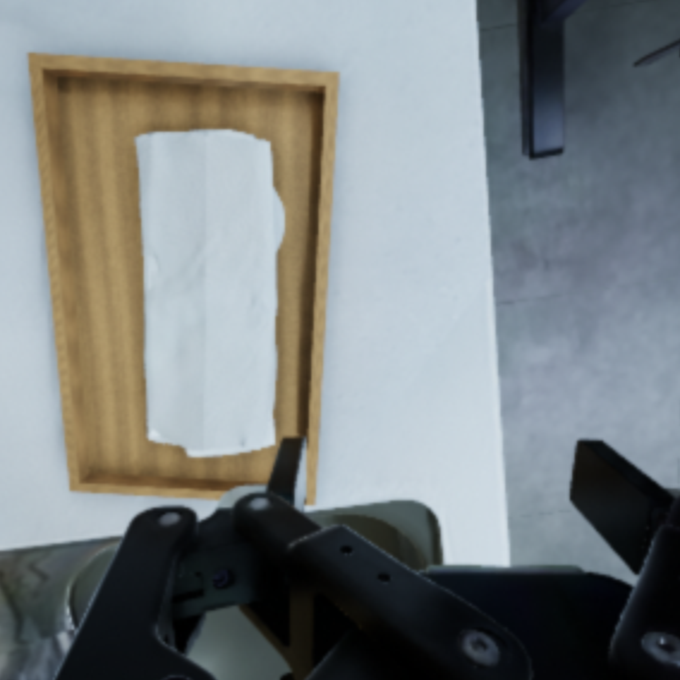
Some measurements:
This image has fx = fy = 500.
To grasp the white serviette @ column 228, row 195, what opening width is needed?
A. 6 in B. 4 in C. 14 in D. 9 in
B.
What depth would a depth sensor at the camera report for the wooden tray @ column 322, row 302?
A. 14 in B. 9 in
A.
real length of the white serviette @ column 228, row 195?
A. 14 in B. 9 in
B.
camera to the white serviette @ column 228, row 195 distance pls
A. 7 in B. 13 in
B.
